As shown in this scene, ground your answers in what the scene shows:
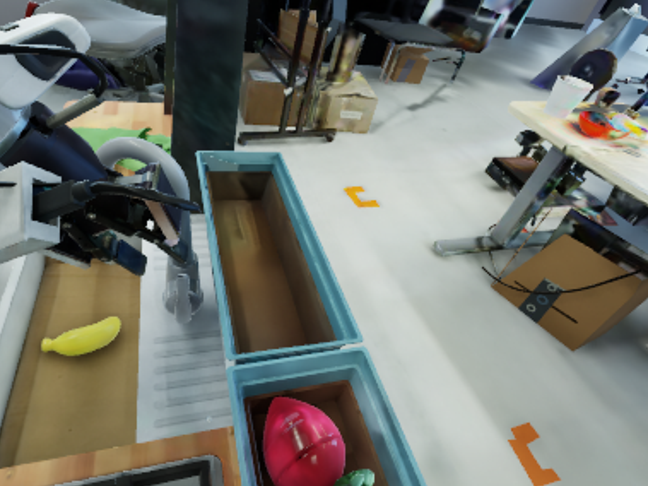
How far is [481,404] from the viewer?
1.157 meters

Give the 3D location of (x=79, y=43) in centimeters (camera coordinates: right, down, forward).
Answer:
(-15.1, -12.3, 21.1)

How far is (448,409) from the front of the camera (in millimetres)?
1119

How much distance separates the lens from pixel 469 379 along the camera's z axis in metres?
1.207

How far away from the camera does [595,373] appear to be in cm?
134.5

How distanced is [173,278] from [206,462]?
0.186 meters

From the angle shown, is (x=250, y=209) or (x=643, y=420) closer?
(x=250, y=209)

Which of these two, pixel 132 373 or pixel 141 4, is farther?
pixel 141 4

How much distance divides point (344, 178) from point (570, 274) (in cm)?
92.9

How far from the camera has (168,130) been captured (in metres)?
0.748

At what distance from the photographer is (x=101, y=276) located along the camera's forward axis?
573 millimetres

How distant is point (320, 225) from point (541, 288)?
2.510 ft

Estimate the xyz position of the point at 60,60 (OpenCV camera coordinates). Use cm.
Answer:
(-15.9, -11.0, 20.6)

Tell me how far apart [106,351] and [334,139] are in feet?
5.706

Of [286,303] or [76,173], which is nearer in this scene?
[76,173]

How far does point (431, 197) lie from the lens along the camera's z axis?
1883 mm

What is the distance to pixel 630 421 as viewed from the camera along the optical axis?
1.248 meters
